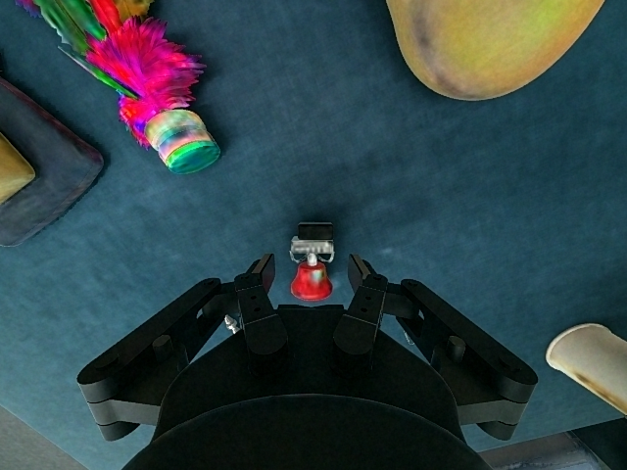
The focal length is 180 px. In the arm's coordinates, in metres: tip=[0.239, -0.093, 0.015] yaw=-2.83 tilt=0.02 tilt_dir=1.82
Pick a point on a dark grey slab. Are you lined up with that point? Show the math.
Dark grey slab: at (43, 142)
Where the gripper would land: (311, 259)
Offset right in the image: about -0.209 m
Offset up in the image: about 0.095 m
Image right, in the arm's axes = (cos(yaw), sin(yaw)) = (cos(-2.83), sin(-2.83)) = (-0.952, -0.307)
Image up, in the arm's axes = (-sin(yaw), cos(yaw)) = (0.307, -0.952)
Move = offset right * image right + offset up * image up = -0.209 * (-0.952, -0.307) + 0.095 * (0.307, -0.952) = (0.228, -0.026) m
Target = tip + move = (0.239, -0.093) + (0.228, -0.026) = (0.467, -0.119) m
Distance to move = sqrt(0.228^2 + (-0.026)^2) = 0.229 m
Lined up (within 0.02 m)? 0.229 >= 0.02, so no
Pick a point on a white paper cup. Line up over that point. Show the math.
White paper cup: at (592, 353)
Where the gripper would land: (311, 259)
Offset right in the image: about 0.297 m
Offset up in the image: about -0.105 m
Image right, in the arm's axes = (cos(yaw), sin(yaw)) = (cos(-2.83), sin(-2.83)) = (-0.952, -0.307)
Image up, in the arm's axes = (-sin(yaw), cos(yaw)) = (0.307, -0.952)
Move = offset right * image right + offset up * image up = 0.297 * (-0.952, -0.307) + (-0.105) * (0.307, -0.952) = (-0.315, 0.009) m
Target = tip + move = (0.239, -0.093) + (-0.315, 0.009) = (-0.076, -0.084) m
Distance to move = sqrt((-0.315)^2 + 0.009^2) = 0.315 m
Lined up to begin with (within 0.02 m)? 0.315 >= 0.02, so no
